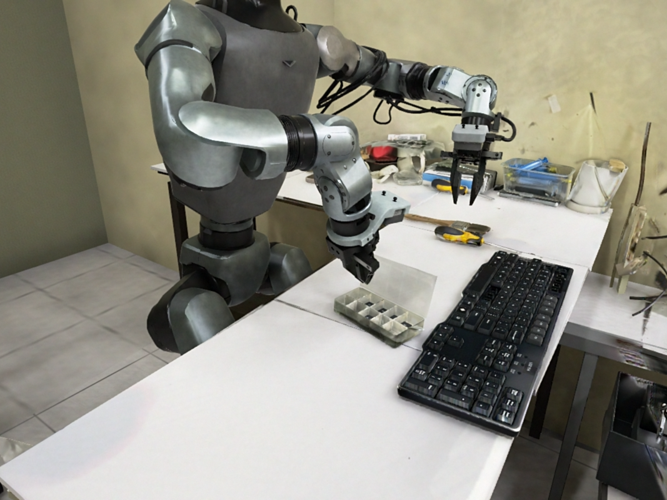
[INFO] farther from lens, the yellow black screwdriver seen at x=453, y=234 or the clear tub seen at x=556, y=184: clear tub
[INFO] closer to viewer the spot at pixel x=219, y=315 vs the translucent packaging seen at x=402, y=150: spot at pixel x=219, y=315
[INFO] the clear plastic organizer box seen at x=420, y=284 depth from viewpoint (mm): 685
